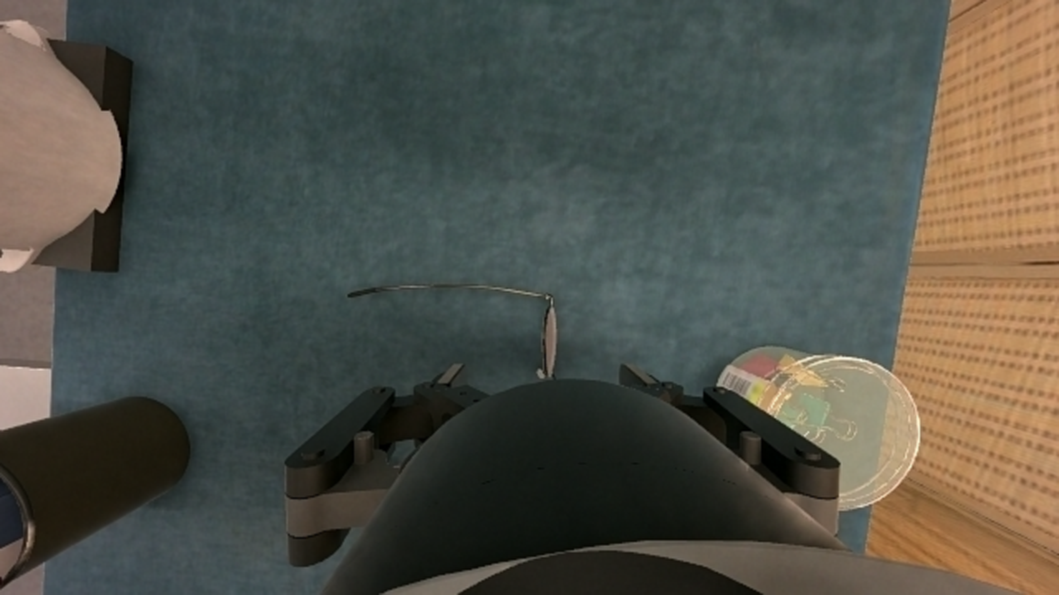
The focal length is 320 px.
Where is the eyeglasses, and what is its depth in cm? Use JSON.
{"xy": [548, 342], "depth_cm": 22.1}
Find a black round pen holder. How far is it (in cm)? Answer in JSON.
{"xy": [60, 509], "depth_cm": 19.3}
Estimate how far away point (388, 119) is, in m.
0.26
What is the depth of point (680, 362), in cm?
26.3
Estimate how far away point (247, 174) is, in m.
0.26
